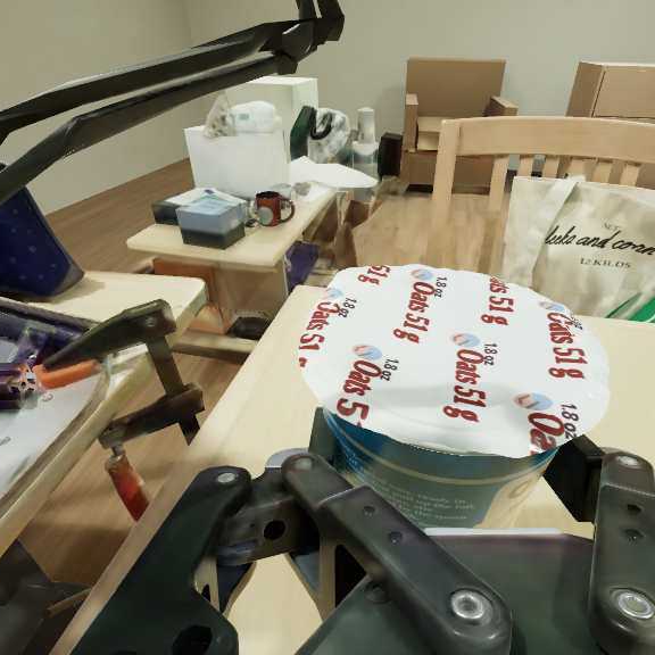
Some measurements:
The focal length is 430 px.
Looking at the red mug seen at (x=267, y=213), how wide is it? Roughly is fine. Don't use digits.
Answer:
Twelve centimetres.
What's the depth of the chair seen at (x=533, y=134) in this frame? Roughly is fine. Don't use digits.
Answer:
Seventy-eight centimetres.
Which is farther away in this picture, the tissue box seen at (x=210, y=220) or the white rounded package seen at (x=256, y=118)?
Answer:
The white rounded package.
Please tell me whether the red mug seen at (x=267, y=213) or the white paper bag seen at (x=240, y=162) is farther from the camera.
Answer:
The white paper bag.
